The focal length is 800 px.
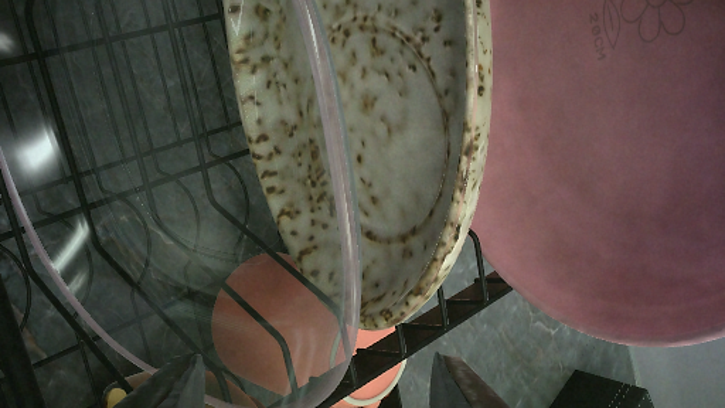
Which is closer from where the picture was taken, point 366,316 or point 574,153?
point 366,316

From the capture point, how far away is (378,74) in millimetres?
242

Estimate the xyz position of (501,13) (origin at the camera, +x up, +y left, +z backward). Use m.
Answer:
(0.071, -0.052, -0.301)

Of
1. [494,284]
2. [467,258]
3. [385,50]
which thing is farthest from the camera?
[467,258]

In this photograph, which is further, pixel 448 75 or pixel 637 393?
pixel 637 393

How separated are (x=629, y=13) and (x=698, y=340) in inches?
4.01

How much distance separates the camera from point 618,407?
2.452 ft

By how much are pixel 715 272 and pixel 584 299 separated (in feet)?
0.153

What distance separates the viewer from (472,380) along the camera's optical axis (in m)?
0.126

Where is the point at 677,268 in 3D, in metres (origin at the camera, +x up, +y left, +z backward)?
(-0.019, -0.094, -0.239)

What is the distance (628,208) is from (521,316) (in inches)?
19.62

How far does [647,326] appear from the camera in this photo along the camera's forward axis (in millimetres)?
233

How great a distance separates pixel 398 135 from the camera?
0.240 metres

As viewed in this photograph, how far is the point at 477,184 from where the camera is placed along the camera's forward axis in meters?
0.208

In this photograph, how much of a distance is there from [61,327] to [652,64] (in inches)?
13.97

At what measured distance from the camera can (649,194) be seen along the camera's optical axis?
0.251 m

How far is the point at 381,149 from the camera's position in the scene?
0.811 ft
